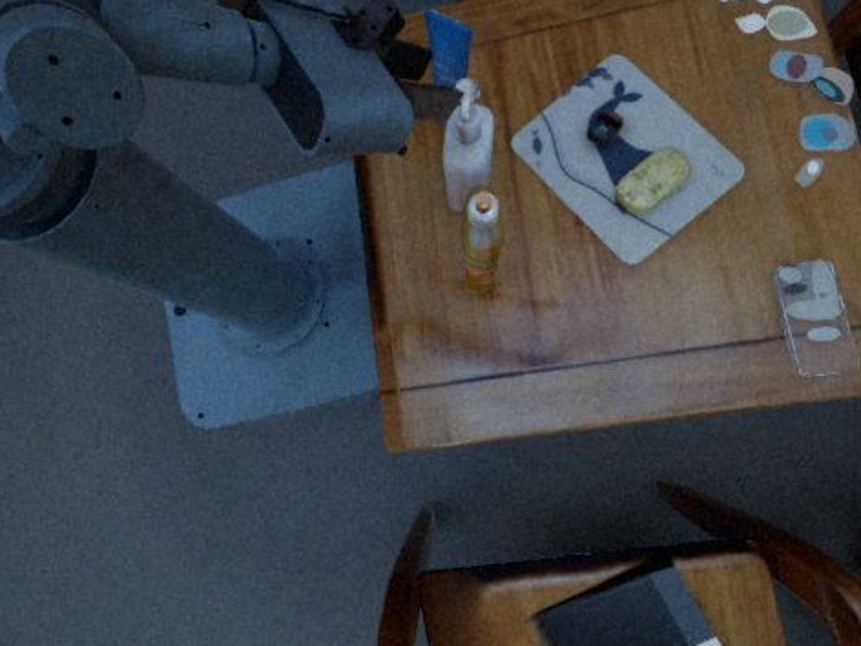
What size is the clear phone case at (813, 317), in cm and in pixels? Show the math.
Physical span ≈ 14.5 cm
Edges: (800, 264), (828, 373)
Span in the image = √((828 − 800)² + (373 − 264)²) = 113 px
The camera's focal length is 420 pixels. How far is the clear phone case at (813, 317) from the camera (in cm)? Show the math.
Depth = focal length × physical span / span in the image = 420 × 14.5 / 113 = 53.9 cm
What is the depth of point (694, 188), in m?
0.590
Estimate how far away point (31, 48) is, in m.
0.162
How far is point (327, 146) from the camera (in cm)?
29.0
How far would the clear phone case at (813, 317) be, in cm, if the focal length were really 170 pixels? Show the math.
Depth = focal length × physical span / span in the image = 170 × 14.5 / 113 = 21.8 cm
